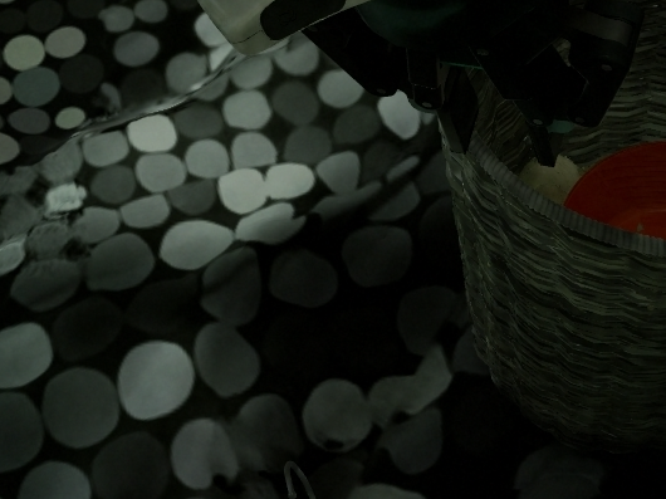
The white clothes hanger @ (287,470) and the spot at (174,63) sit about 0.34 metres from each other.
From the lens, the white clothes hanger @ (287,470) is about 1.15 metres away.
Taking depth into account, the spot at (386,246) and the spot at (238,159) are 0.10 metres apart.
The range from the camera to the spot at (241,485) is 1.20 metres.
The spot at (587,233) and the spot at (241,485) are 0.31 metres apart.
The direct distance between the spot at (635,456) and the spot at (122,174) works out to 0.34 metres.
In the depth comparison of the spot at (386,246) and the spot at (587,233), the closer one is the spot at (587,233).
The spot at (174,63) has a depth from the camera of 1.39 metres.
